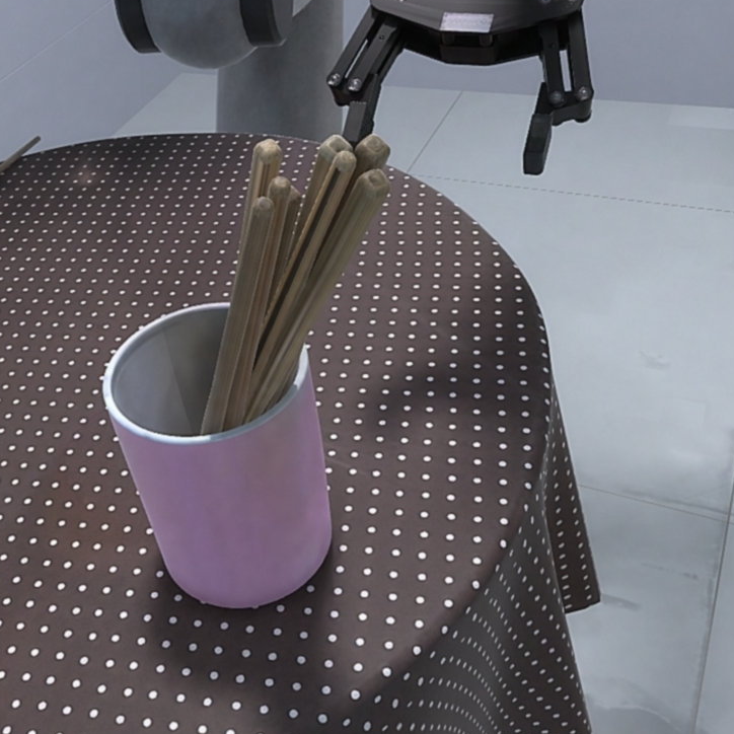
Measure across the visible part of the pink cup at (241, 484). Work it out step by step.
Physical size ~ 13.6 cm
Opposite edges: (183, 309), (280, 599)
Size in pixels = sqrt((280 - 183)**2 + (599 - 309)**2) = 306 px
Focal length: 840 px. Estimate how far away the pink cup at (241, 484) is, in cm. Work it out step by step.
Distance = focal length * physical size / size in pixels = 840 * 13.6 / 306 = 37.3 cm
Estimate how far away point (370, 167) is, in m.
0.183
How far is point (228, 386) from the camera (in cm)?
27.0
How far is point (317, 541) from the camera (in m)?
0.379
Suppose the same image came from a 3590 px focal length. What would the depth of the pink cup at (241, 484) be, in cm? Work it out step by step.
Distance = focal length * physical size / size in pixels = 3590 * 13.6 / 306 = 159.6 cm
